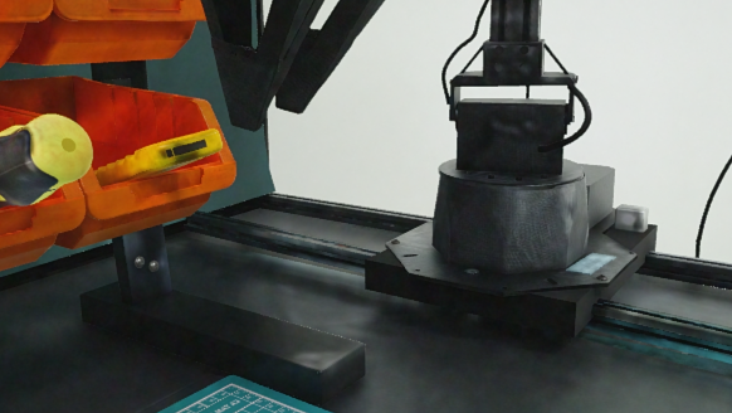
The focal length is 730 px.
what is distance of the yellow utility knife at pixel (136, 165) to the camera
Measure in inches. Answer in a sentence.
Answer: In this image, the depth of the yellow utility knife at pixel (136, 165) is roughly 15.1in.
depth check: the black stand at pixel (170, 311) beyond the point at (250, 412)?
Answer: yes
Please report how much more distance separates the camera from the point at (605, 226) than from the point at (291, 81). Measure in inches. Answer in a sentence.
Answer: Behind the point at (291, 81), at a greater camera distance, sits the point at (605, 226), by 16.2in.
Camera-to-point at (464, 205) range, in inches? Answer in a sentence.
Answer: The depth of the point at (464, 205) is 23.5in.
